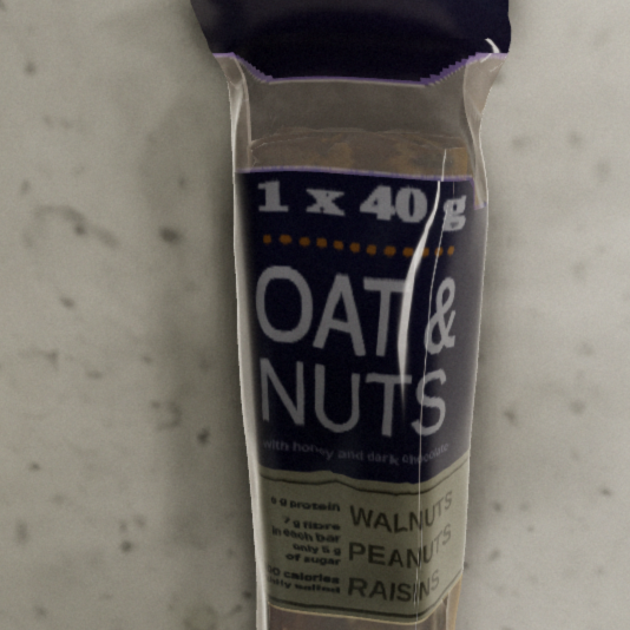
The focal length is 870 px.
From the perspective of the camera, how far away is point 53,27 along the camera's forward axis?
13.0 centimetres

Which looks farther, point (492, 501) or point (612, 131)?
point (492, 501)

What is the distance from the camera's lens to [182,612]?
6.37 inches

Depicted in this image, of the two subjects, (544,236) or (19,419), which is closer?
(544,236)

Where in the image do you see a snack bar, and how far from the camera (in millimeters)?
(350, 106), 112 millimeters

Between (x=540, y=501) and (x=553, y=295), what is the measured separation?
3.6 cm

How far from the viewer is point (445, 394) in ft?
0.40

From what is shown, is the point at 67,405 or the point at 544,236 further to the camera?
the point at 67,405

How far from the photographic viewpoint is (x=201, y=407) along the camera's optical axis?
0.483ft

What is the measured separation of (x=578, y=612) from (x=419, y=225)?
0.08m

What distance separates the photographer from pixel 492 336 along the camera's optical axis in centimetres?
13.5

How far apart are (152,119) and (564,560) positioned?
99 millimetres

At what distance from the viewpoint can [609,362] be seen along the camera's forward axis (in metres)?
0.13

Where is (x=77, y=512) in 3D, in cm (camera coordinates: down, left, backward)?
(3.6, 4.3, -15.8)

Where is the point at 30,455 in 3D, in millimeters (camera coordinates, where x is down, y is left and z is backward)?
(25, 50, -156)

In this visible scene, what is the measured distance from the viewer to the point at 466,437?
0.429 ft

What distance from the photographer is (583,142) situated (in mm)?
123
